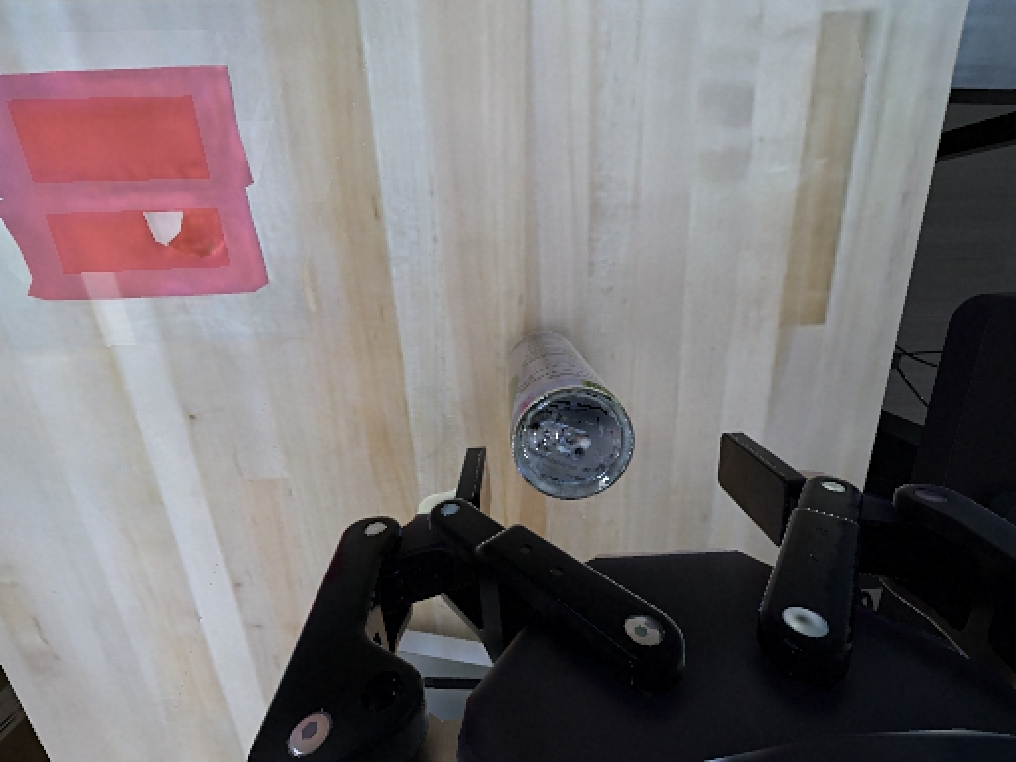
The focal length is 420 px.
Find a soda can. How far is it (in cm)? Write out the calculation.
Location: (590, 439)
Endpoints: (514, 457), (602, 381)
Span in the image = sqrt((602 - 514)^2 + (457 - 381)^2) = 116 px
Real span: about 5.0 cm
Distance = focal length * real span / span in the image = 420 * 5.0 / 116 = 18.1 cm
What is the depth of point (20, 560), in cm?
34.0
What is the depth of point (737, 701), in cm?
6.1
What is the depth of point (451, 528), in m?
0.101
